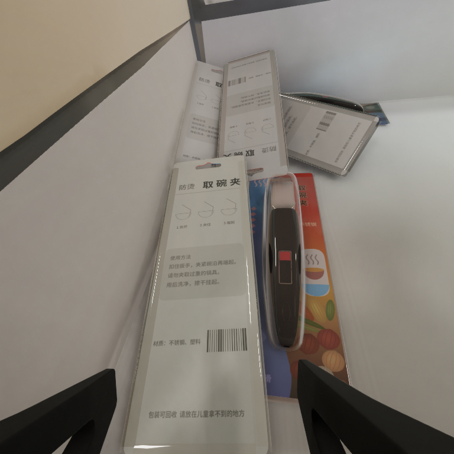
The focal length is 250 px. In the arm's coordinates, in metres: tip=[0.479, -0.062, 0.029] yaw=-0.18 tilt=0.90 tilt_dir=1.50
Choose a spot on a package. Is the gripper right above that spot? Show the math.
Package: pixel (334, 142)
Going straight down, the gripper lands at: (227, 405)
Offset right in the image ≈ 0.118 m
Offset up in the image ≈ 0.237 m
Image right, in the arm's axes = (cos(yaw), sin(yaw)) = (cos(-0.18), sin(-0.18)) = (0.984, -0.179)
Image up, in the arm's axes = (-sin(yaw), cos(yaw)) = (0.179, 0.984)
Move = offset right × image right + offset up × image up = 0.118 × (0.984, -0.179) + 0.237 × (0.179, 0.984) = (0.159, 0.212) m
Goal = tip + move = (0.479, -0.062) + (0.159, 0.212) = (0.638, 0.150) m
Distance to move = √(0.159² + 0.212²) = 0.265 m
Lined up (within 0.02 m)? 0.265 ≥ 0.02, so no
